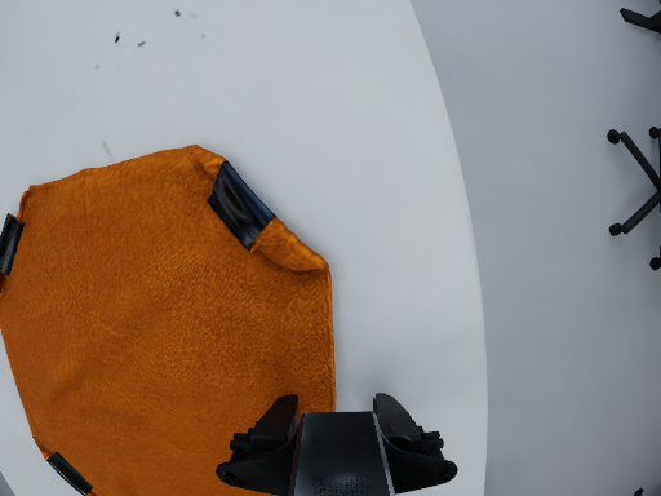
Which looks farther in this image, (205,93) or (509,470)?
(509,470)

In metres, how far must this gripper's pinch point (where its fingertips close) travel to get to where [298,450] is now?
0.092

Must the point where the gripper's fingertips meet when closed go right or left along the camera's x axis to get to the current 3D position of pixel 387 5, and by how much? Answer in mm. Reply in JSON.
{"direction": "right", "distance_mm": 35}

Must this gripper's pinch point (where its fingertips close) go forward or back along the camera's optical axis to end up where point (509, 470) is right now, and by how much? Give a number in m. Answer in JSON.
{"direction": "forward", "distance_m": 0.796}

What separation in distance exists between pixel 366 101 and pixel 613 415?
1.776m

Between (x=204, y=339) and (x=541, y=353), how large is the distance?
1165 millimetres

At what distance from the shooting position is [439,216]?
0.577 feet

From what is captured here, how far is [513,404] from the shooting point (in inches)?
37.34

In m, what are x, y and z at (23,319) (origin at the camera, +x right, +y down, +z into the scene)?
(-0.248, 0.058, 0.174)

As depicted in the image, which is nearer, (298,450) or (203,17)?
(298,450)

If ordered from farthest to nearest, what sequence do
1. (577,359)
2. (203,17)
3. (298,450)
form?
(577,359), (203,17), (298,450)

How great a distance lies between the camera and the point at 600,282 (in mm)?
928

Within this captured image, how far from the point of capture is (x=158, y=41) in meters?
0.167

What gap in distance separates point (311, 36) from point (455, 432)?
0.271 m

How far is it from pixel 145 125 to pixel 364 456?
207 millimetres

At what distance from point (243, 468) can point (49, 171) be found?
23.3cm

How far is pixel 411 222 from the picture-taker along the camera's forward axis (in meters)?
0.176

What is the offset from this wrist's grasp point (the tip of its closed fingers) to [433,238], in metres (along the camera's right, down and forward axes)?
(0.055, -0.097, 0.003)

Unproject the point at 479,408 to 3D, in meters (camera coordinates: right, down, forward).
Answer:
(0.100, 0.108, 0.184)

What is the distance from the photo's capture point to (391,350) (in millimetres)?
180

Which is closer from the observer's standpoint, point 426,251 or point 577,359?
point 426,251

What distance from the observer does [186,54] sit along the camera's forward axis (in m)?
0.168

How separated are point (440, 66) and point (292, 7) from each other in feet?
2.980

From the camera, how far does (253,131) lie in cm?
17.2

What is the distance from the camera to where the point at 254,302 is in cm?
17.5

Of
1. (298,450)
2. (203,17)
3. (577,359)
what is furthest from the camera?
(577,359)

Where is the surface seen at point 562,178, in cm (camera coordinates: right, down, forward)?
(79.9, -23.8, 90.4)
